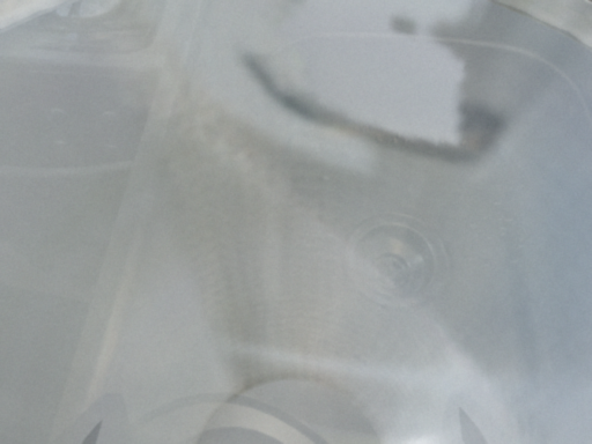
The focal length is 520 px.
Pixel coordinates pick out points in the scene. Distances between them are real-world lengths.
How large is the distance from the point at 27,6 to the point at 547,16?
52 millimetres

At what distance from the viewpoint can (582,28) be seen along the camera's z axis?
0.049 meters

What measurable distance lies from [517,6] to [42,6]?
4.9 centimetres

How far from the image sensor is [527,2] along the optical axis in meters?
0.052

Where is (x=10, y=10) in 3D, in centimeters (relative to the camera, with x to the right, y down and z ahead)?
(-2.8, -2.1, 5.2)

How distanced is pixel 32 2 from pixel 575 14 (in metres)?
0.054

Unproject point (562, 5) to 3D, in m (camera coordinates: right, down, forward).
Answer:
(0.026, -0.021, 0.050)

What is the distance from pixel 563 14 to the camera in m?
0.050

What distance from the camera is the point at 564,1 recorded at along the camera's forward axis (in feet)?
0.164

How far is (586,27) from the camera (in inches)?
1.92

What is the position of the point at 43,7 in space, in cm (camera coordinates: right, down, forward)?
(-2.6, -2.2, 5.4)

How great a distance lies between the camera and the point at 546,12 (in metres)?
0.051

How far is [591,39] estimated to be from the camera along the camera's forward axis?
0.049 metres

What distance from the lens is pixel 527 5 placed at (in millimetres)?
52

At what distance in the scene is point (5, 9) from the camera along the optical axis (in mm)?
51
